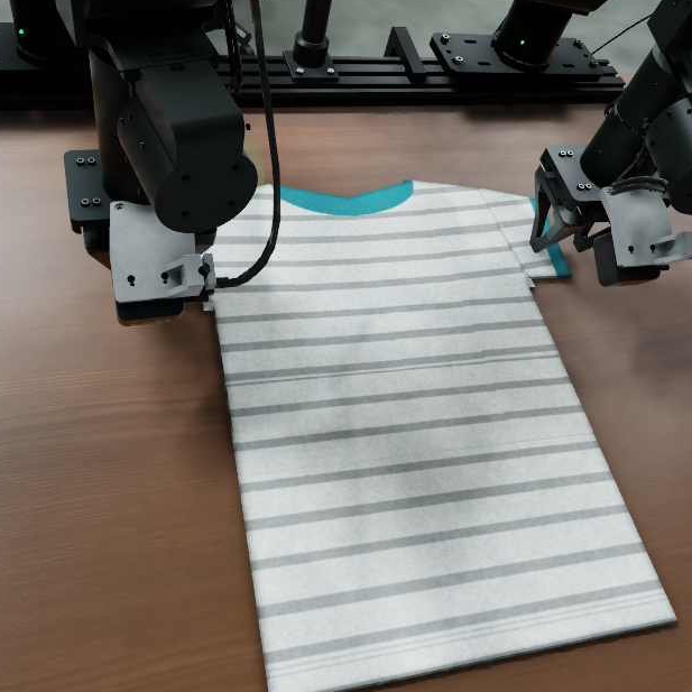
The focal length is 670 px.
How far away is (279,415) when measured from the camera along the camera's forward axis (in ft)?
1.60

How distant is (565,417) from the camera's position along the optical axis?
543 mm

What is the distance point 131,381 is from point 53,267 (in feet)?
0.41

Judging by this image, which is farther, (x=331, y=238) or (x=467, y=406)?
(x=331, y=238)

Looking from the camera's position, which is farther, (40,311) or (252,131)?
(252,131)

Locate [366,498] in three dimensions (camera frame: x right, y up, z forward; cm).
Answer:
(1.4, -10.6, 46.7)

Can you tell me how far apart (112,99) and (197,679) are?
335mm

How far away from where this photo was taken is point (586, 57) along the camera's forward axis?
781 millimetres

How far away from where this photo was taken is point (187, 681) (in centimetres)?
38.7

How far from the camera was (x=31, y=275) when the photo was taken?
51.1 centimetres

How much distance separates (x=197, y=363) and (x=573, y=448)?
0.30 metres

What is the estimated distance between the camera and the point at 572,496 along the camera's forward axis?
1.656ft

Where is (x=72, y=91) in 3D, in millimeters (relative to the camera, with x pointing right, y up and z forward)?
(-257, 239, 608)

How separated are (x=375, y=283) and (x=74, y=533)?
1.008ft

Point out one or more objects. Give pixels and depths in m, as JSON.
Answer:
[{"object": "striped shirt", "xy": [423, 507], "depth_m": 0.473}]

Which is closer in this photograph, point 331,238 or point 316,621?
point 316,621

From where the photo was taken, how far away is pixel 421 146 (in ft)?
2.30

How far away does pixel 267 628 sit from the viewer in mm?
407
